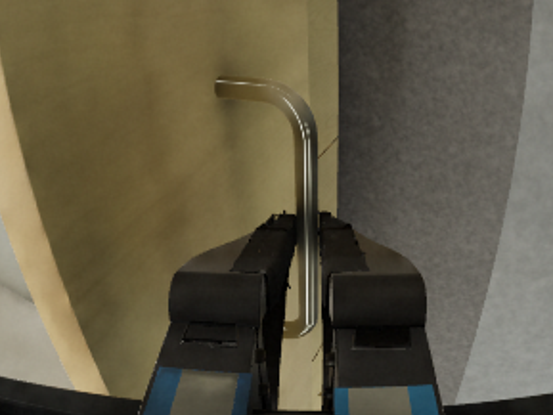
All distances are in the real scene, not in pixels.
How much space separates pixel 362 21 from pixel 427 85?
17.1cm

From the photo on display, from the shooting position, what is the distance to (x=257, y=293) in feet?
0.28

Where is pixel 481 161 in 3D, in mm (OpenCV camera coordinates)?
(397, -86, 856)

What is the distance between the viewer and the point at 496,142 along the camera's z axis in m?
0.82

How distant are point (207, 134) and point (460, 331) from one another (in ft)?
3.56

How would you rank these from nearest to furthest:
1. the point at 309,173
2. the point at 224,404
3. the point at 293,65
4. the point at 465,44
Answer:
1. the point at 224,404
2. the point at 309,173
3. the point at 293,65
4. the point at 465,44

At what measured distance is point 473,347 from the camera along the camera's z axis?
1.07 m

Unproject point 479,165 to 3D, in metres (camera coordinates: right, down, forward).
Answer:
(0.395, -0.079, 0.861)

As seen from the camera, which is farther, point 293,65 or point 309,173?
point 293,65

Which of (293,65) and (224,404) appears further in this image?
(293,65)

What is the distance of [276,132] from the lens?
7.65 inches

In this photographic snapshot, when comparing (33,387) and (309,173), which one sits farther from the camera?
(309,173)

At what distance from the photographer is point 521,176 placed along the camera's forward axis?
2.726 ft

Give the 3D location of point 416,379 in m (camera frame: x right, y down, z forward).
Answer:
(0.023, 0.029, 0.072)

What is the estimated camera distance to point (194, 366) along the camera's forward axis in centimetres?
7.7

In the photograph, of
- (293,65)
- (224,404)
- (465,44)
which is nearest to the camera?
(224,404)

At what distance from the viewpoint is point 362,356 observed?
7.8 centimetres

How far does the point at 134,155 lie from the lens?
120 millimetres

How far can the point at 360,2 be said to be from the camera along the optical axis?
0.81 metres

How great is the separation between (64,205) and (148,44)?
4.7 centimetres

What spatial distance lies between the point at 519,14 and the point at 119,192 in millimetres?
807

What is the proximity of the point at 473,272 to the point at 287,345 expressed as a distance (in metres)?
0.84
